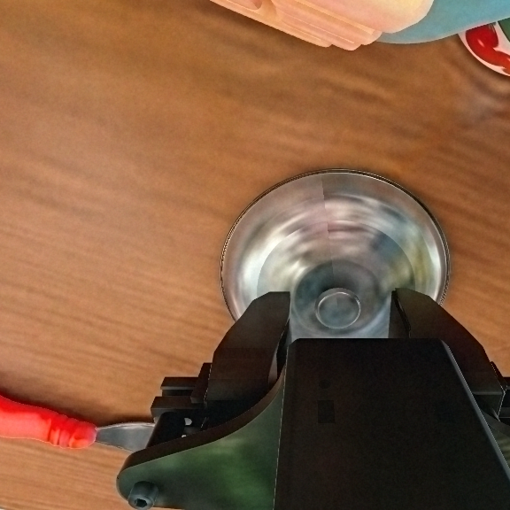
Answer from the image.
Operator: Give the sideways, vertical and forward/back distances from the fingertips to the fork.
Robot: The fork is 14.7 centimetres to the left, 6.1 centimetres down and 0.9 centimetres forward.
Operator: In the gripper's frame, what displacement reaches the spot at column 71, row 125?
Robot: The TCP reaches the spot at column 71, row 125 after a tool-frame translation of 9.4 centimetres to the left, 6.3 centimetres up and 2.4 centimetres forward.
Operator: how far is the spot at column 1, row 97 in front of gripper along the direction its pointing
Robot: 2.4 centimetres forward.
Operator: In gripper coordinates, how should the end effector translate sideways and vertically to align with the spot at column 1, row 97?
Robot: To center the spot at column 1, row 97 on the tool axis, the gripper moves 11.6 centimetres to the left and 7.2 centimetres up.
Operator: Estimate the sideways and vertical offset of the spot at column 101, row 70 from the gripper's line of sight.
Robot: Approximately 8.0 centimetres to the left and 8.1 centimetres up.
